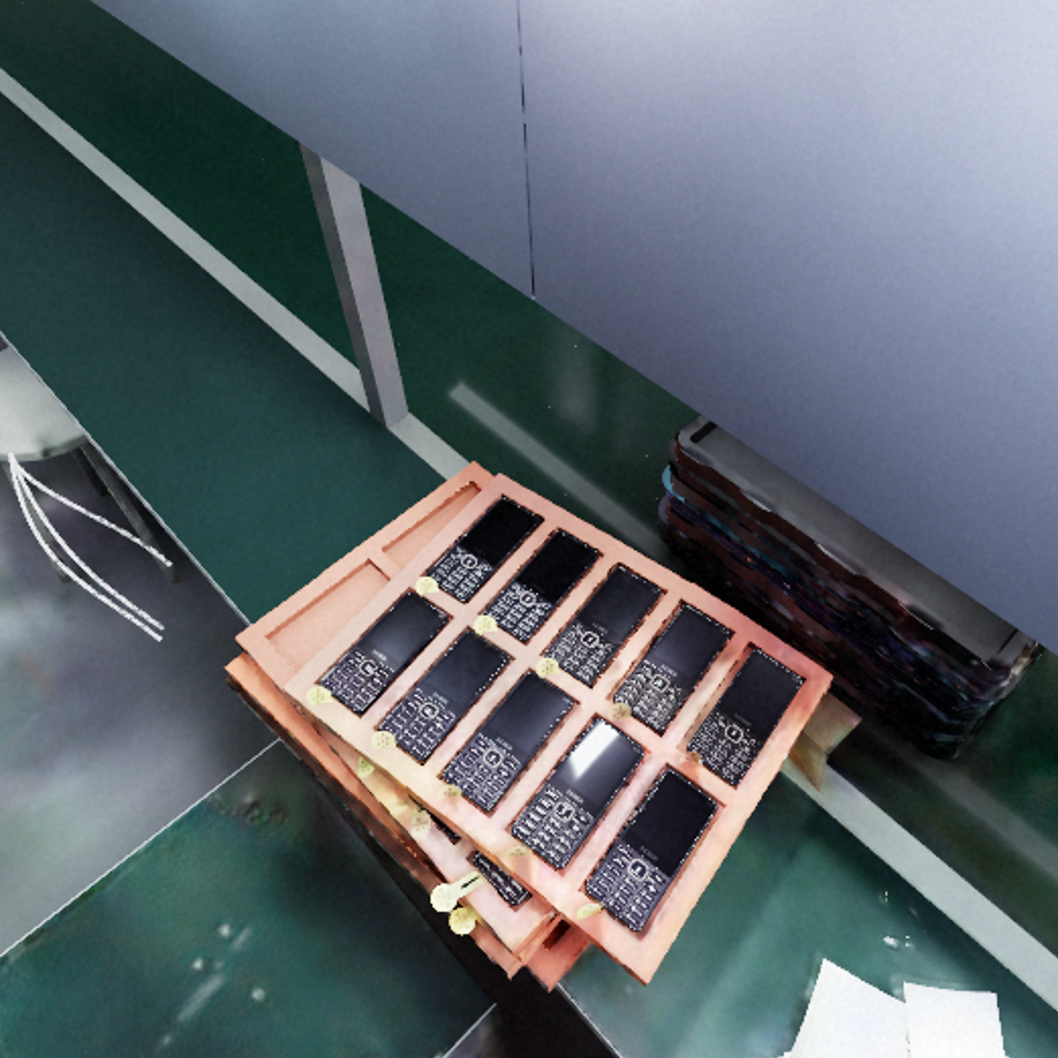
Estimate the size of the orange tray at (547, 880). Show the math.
Physical size ≈ 40.9 cm
Edges: (406, 564), (740, 832)
Apparent size = sqrt((740 - 406)^2 + (832 - 564)^2) = 428 px
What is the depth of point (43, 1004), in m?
1.076
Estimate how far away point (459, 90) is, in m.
0.475
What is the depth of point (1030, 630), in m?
0.391
